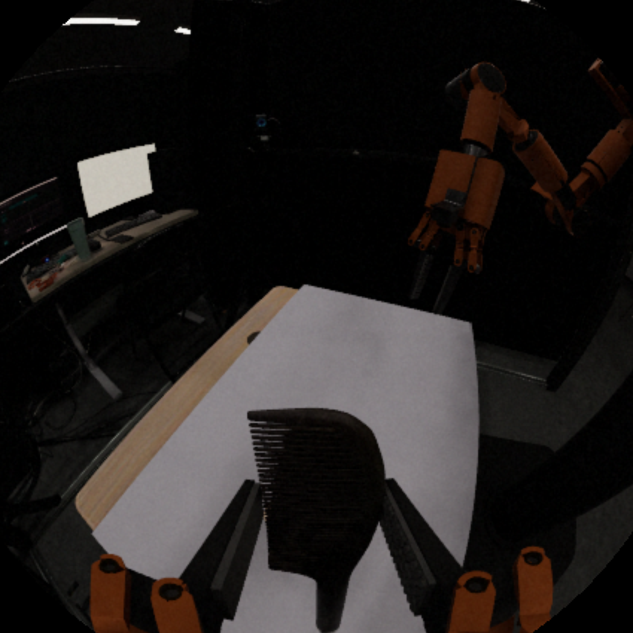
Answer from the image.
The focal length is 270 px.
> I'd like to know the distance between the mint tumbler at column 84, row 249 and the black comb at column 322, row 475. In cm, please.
About 129.0 cm apart.
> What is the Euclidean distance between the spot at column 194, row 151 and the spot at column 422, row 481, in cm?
160.5 cm
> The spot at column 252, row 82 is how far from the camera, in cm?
Depth: 105.7 cm.
